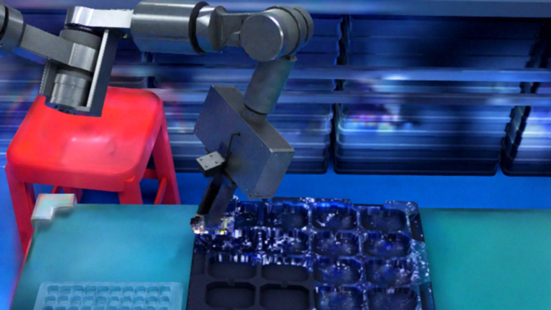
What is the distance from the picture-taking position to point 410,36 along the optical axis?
2.097 metres

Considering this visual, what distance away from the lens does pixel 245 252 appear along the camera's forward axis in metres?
1.189

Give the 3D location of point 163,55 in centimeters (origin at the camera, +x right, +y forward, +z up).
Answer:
(-31.6, 212.8, 28.1)

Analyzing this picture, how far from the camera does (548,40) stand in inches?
83.27

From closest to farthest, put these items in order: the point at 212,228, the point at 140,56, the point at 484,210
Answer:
the point at 212,228
the point at 484,210
the point at 140,56

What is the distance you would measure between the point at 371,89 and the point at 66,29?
1.298 meters

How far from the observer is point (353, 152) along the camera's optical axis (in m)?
2.403

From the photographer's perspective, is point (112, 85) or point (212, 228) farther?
point (112, 85)

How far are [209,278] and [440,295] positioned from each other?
0.351 m

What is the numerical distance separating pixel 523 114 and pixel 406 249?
1277 mm

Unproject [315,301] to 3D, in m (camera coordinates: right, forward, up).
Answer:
(0.060, 1.124, -0.219)

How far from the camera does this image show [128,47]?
2116 mm

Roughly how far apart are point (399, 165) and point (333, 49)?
51.9cm

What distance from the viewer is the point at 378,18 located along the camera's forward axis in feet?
6.741

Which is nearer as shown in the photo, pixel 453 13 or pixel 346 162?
pixel 453 13

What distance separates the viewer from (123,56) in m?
2.136

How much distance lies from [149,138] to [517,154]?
1212 millimetres

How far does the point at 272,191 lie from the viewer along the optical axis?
1.048 metres

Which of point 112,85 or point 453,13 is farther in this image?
point 112,85

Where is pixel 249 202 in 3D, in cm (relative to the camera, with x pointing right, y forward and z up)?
(-4.3, 124.4, -7.9)

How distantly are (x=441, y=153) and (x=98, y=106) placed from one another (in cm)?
156.9

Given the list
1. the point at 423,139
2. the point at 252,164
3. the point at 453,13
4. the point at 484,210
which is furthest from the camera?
the point at 423,139

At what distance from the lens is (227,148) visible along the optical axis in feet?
3.486
